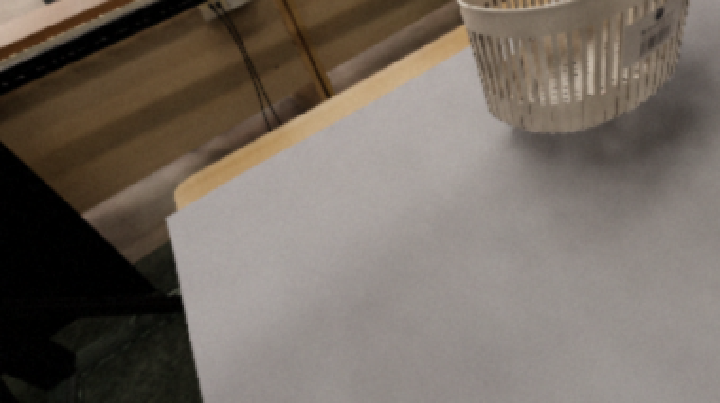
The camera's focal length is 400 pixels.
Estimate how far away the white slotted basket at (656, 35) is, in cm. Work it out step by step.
True size ≈ 14.2 cm
Edges: (466, 31), (683, 31)
Size in pixels = 683 - 466 = 217 px
Distance from the camera = focal length * true size / size in pixels = 400 * 14.2 / 217 = 26.2 cm
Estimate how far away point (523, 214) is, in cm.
29.8
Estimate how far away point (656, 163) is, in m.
0.298
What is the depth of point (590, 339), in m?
0.224
